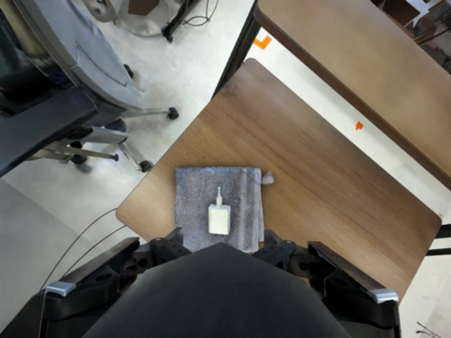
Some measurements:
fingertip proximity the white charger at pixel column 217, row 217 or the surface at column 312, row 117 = the white charger at pixel column 217, row 217
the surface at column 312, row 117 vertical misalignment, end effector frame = 8.4in up
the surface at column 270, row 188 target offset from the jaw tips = 4.0in right, 1.9in up, 6.1in forward
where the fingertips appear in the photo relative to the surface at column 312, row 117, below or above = below
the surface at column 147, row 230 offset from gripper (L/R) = 6.0in left
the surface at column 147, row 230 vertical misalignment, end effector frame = 1.3in down
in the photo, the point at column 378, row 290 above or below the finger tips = below
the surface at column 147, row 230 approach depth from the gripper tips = 5.1in
